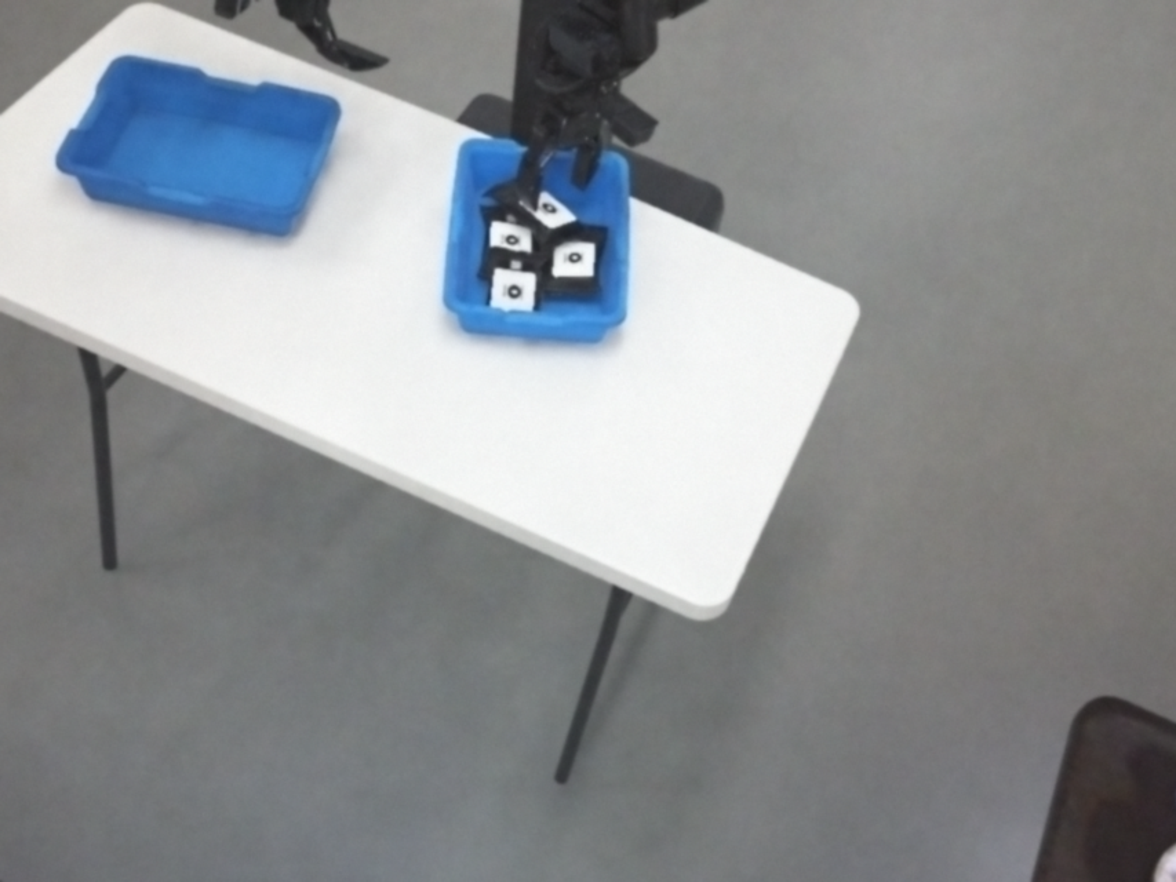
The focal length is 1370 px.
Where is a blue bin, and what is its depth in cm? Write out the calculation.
Pixel: (184, 159)
Edge pixels: (80, 120), (321, 169)
Span in pixels = sqrt((321 - 80)^2 + (169 - 120)^2) = 246 px
Real span ≈ 32.1 cm
Depth = focal length * real span / span in pixels = 1370 * 32.1 / 246 = 178.8 cm
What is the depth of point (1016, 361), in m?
3.032
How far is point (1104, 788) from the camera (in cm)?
161.6
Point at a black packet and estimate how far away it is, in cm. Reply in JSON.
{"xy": [567, 226], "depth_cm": 189.4}
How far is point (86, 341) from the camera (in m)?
1.728
